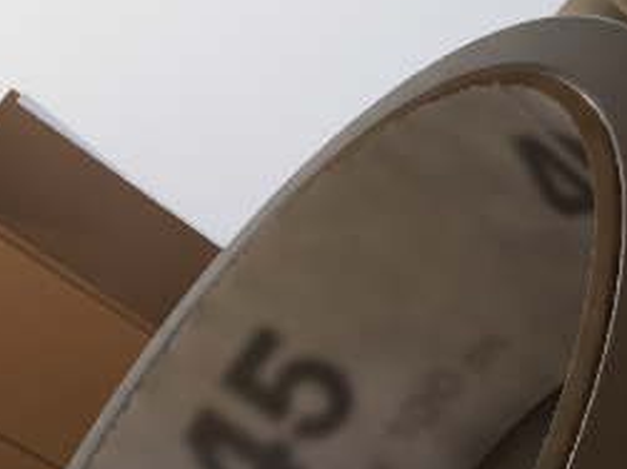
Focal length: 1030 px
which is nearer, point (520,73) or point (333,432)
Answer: Point (520,73)
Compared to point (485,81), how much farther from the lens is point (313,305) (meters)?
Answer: 0.032 meters
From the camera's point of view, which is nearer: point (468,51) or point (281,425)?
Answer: Point (468,51)
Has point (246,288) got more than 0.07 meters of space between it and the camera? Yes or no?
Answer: Yes
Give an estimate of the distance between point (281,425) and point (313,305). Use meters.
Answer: 0.015 meters
